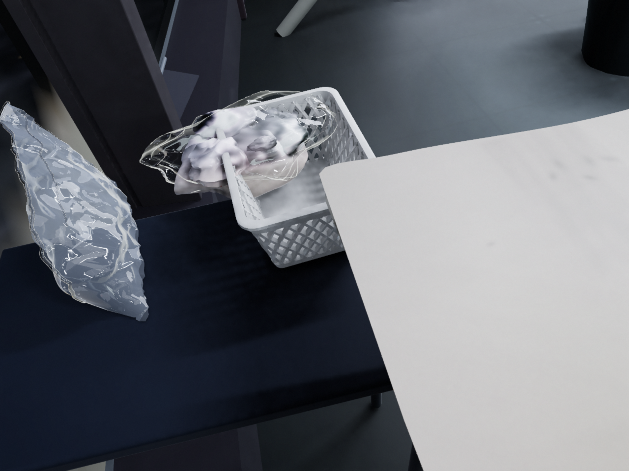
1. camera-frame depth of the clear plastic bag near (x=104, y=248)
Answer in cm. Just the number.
43.0
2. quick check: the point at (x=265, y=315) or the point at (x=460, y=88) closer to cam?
point at (x=265, y=315)
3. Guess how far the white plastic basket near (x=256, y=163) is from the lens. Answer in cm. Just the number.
43.3
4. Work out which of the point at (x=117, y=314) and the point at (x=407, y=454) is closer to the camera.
point at (x=117, y=314)
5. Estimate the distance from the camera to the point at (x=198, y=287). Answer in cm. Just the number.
44.8
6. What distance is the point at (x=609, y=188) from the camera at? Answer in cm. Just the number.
29.1
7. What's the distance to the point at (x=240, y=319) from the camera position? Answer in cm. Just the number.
42.1
